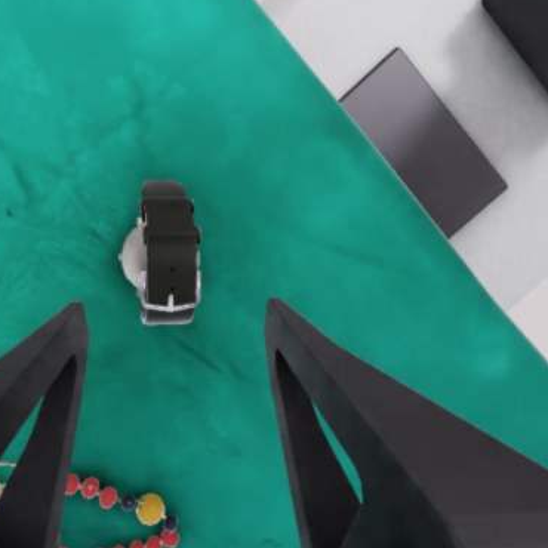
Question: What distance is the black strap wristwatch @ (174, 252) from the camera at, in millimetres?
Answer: 138 millimetres.

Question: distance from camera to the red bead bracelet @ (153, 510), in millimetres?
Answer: 211 millimetres.

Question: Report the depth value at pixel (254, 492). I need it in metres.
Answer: 0.235 metres.

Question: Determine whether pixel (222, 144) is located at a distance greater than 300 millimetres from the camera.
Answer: No.

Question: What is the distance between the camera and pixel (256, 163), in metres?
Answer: 0.205 metres.

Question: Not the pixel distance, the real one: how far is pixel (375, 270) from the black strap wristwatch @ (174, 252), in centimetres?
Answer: 12.3 centimetres.

